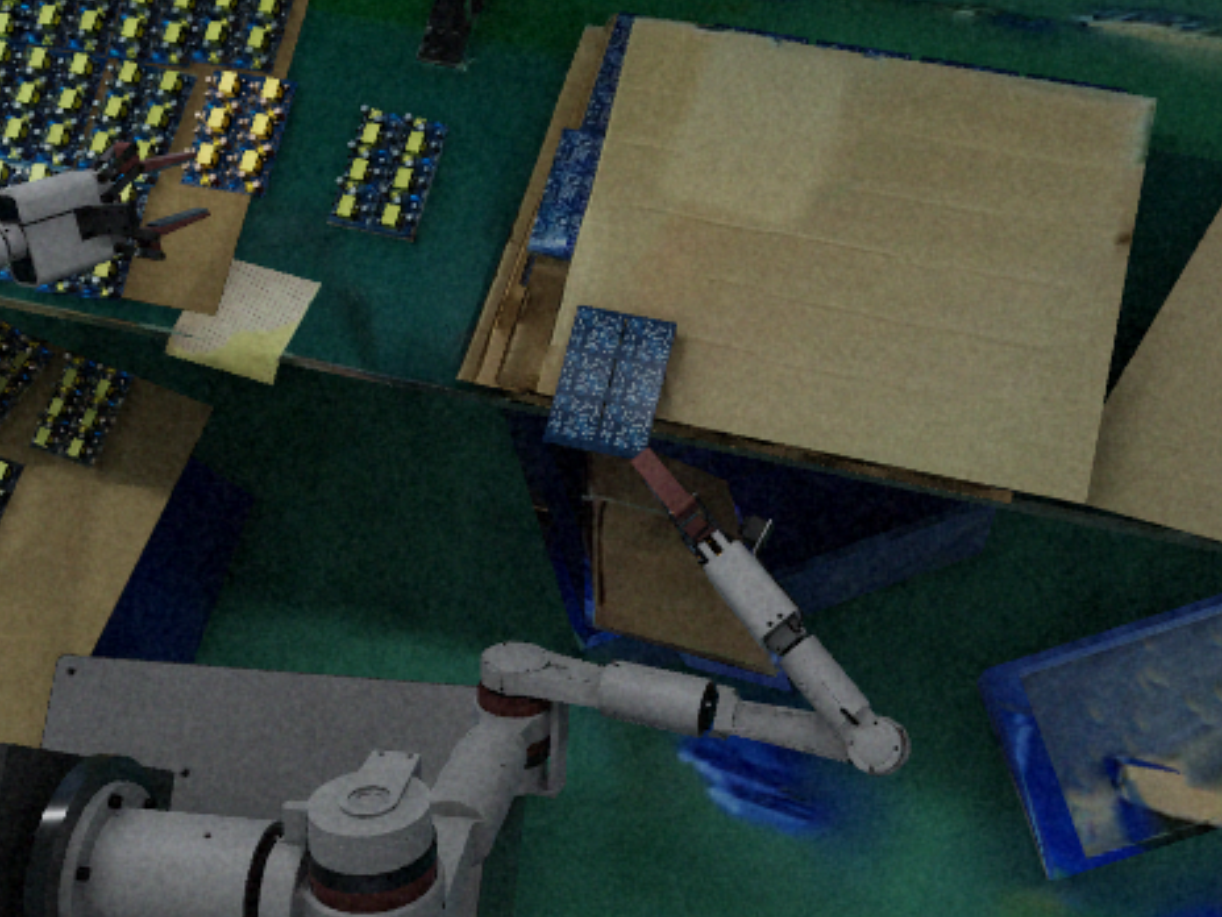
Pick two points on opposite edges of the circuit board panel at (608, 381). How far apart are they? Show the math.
True size ≈ 9.7 cm
Edge pixels: (561, 370), (661, 394)
Size in the image = √((661 − 561)² + (394 − 370)²) = 103 px
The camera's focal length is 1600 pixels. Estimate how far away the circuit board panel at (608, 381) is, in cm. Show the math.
Distance = focal length × true size / size in the image = 1600 × 9.7 / 103 = 150.7 cm
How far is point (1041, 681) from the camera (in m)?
2.195
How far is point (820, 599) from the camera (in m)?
2.187
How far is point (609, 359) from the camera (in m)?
1.477
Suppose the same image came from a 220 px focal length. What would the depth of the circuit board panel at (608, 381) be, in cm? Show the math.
Distance = focal length × true size / size in the image = 220 × 9.7 / 103 = 20.7 cm
